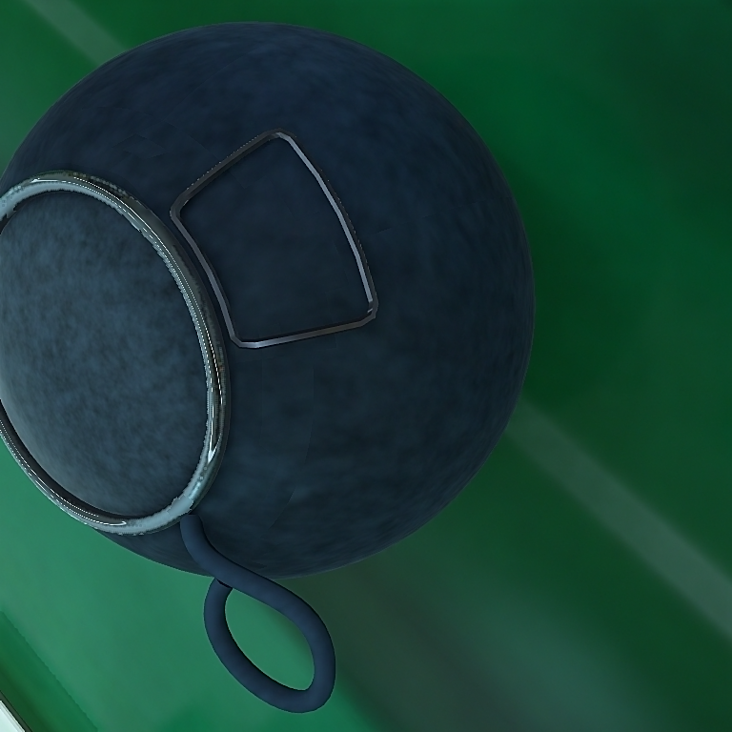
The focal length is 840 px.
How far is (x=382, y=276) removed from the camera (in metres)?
0.148

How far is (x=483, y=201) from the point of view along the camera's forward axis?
0.167 meters

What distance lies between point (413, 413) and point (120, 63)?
91mm

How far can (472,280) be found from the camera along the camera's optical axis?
160 mm

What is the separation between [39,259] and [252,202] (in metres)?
0.044

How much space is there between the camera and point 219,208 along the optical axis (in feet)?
0.468

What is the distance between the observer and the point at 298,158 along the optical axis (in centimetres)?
14.7

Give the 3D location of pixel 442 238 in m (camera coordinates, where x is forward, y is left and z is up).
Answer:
(0.155, -0.014, 0.024)

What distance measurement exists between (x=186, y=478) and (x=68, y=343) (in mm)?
34

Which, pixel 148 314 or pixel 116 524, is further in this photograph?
pixel 116 524

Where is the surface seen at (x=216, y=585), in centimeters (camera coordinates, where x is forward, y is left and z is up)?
(15.6, 2.8, -4.1)

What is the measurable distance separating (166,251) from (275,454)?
0.040 meters

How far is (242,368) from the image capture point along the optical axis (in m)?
0.143

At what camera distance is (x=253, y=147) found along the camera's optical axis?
145mm

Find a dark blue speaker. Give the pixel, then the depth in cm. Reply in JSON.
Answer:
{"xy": [253, 389], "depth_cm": 14.4}

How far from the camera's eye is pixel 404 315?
0.150 meters

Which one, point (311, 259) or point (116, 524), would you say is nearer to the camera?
point (311, 259)
